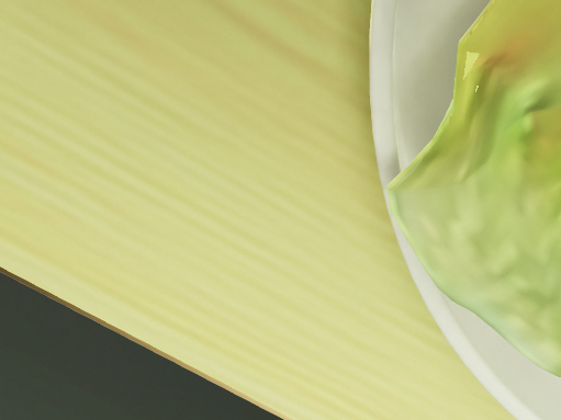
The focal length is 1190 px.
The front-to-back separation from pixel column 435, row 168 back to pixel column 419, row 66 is 26 millimeters.
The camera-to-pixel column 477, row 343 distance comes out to 204 millimeters.
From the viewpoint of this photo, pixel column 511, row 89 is 194 millimeters away.
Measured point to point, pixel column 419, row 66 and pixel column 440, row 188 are 33 millimeters apart.
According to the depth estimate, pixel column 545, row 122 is 199 millimeters from the camera.
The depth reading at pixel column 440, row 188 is 175 millimeters.
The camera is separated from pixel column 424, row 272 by 192 millimeters.
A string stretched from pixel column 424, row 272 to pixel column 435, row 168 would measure 24 millimeters.
